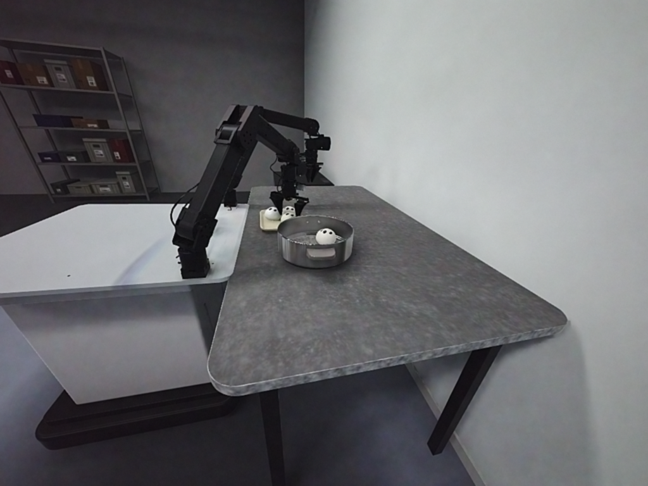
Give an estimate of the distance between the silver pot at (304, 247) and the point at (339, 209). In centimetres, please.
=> 59.5
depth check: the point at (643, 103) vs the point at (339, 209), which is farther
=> point at (339, 209)
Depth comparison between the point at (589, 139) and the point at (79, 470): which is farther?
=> point at (79, 470)
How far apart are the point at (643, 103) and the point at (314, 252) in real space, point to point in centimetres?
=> 68.0
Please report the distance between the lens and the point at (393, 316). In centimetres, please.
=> 49.6
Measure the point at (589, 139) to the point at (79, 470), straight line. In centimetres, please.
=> 177.6
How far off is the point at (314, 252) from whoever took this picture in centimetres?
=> 59.5
